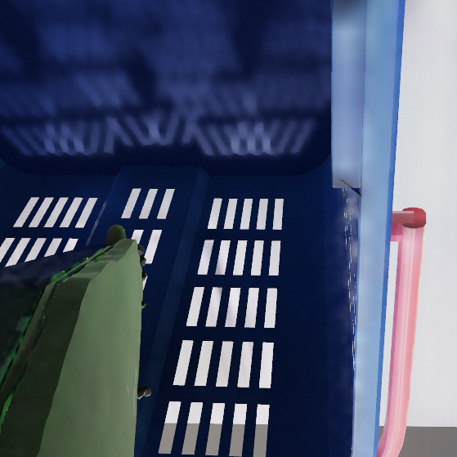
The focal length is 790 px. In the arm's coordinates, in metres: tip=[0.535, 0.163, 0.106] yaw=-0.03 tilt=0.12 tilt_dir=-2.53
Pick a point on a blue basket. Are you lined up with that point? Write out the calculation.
Blue basket: at (105, 87)
Spot straight below the gripper: (371, 122)
Error right in the image: about -0.095 m
Error up in the image: about -0.062 m, after correcting for the viewing angle (in raw pixels, the point is above the landing spot)
Image right, in the arm's axes = (cos(yaw), sin(yaw)) = (cos(-0.03), sin(-0.03)) = (1.000, -0.030)
Image up, in the arm's axes = (-sin(yaw), cos(yaw)) = (0.030, 1.000)
Move = error right * image right + error up * image up = -0.095 * (1.000, -0.030) + (-0.062) * (0.030, 1.000) = (-0.097, -0.059) m
Goal = tip + move = (0.535, 0.163) + (-0.097, -0.059) = (0.438, 0.104) m
Distance to move = sqrt((-0.097)^2 + (-0.059)^2) = 0.114 m
Lined up (within 0.02 m)? 0.114 >= 0.02, so no
